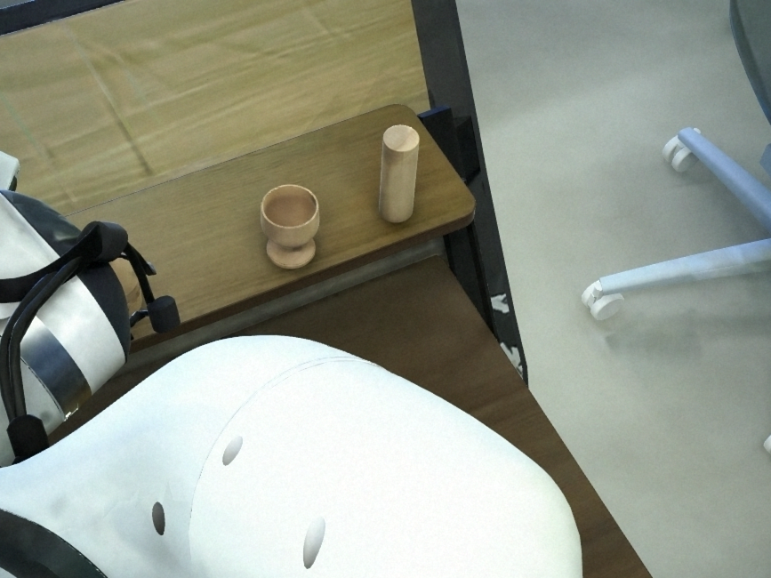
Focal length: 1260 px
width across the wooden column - 1in
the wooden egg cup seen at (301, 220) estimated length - 3in
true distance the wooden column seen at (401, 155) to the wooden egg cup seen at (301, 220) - 4in
